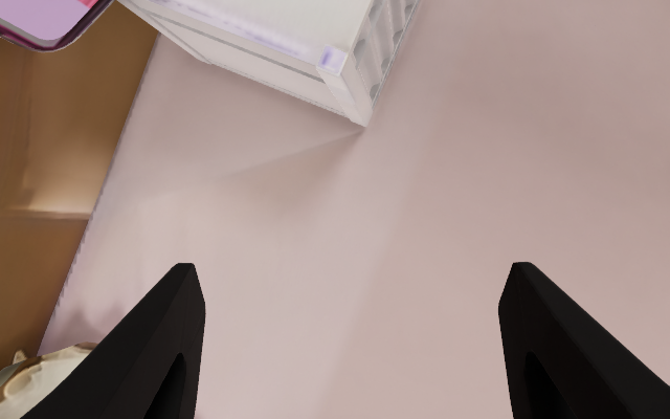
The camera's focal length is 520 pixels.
The surface at column 504, row 332 sits 96mm from the camera.
Between the surface at column 535, row 333 and the surface at column 92, row 347, the one that lies farther from the camera is the surface at column 92, row 347.
From where the picture was taken, the surface at column 58, row 365 is about 258mm away.
The distance from the camera to the surface at column 46, row 216 is 245mm.
The camera's distance to the surface at column 18, row 14 comes out to 160mm.
